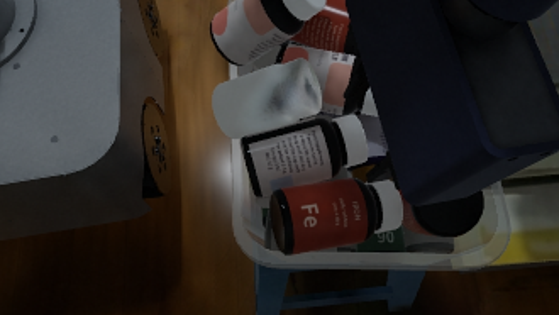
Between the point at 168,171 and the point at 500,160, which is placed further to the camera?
the point at 168,171

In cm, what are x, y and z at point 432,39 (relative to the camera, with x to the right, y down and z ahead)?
(7.3, -5.6, 22.5)

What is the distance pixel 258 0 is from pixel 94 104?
0.443 meters

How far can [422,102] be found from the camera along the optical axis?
0.791 feet

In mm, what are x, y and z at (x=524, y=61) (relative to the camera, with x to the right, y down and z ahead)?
(113, -44, 220)

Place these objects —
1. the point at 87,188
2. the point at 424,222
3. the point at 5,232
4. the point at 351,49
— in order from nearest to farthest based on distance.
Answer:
1. the point at 424,222
2. the point at 351,49
3. the point at 87,188
4. the point at 5,232

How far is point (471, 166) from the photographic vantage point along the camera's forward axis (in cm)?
21.4

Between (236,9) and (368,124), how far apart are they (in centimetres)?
17.2

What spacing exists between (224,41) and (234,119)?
0.091 m

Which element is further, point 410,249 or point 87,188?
point 87,188

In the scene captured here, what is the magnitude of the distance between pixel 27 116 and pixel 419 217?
2.163 ft

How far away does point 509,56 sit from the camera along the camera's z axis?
219 millimetres

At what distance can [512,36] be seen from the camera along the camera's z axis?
0.735ft

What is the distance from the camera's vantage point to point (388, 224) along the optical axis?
417 mm

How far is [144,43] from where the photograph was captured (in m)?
0.979

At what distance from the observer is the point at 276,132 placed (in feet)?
1.389

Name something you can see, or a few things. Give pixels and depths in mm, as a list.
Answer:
- pale label bottle [297,166]: 414 mm
- plastic bin [497,231]: 404 mm

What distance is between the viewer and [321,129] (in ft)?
1.373
